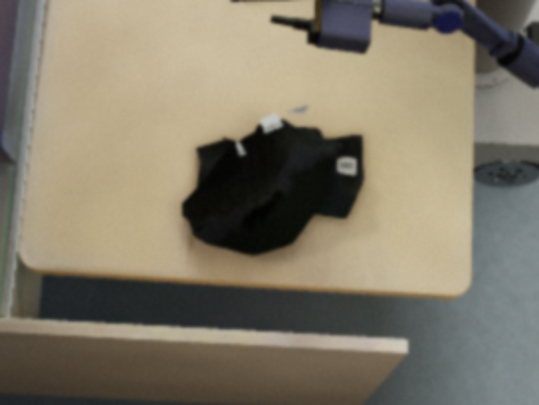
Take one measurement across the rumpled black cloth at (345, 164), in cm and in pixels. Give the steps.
Actual size ≈ 17.8 cm
Edge pixels: (335, 218), (351, 135)
Size in the image = √((351 - 335)² + (218 - 135)²) = 85 px
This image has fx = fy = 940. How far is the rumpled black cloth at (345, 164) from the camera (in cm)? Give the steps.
Depth = focal length × actual size / size in the image = 940 × 17.8 / 85 = 196.8 cm
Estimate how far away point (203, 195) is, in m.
1.80
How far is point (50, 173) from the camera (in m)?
1.84
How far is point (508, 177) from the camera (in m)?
2.61
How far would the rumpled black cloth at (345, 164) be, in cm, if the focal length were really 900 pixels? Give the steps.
Depth = focal length × actual size / size in the image = 900 × 17.8 / 85 = 188.5 cm
